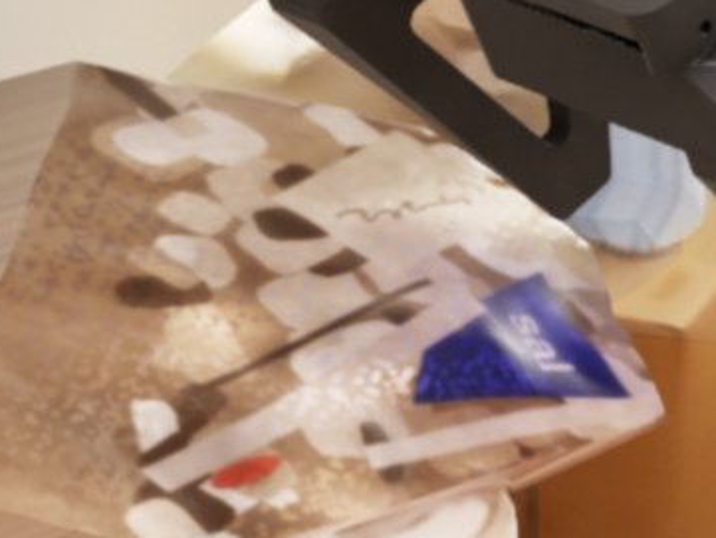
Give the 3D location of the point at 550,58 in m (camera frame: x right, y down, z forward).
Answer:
(0.032, -0.035, 0.781)

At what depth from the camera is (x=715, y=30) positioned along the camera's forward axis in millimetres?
756

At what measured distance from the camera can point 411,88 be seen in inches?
33.52

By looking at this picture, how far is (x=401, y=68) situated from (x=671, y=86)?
100 mm

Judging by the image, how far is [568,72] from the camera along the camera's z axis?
0.78 metres

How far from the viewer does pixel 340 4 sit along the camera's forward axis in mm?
837

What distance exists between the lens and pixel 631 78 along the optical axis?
0.77 m

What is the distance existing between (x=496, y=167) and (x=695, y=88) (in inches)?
4.69

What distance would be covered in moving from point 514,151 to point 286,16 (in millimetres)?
54

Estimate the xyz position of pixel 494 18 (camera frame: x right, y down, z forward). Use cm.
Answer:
(2.3, -4.2, 78.4)

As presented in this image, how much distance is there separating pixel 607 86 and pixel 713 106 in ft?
0.09

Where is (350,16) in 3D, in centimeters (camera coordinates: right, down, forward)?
(-0.1, -4.5, 83.9)

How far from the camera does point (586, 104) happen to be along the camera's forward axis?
77.9 centimetres

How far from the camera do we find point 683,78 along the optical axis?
0.76 m

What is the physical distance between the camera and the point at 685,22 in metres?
0.75

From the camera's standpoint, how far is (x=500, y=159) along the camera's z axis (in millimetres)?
869
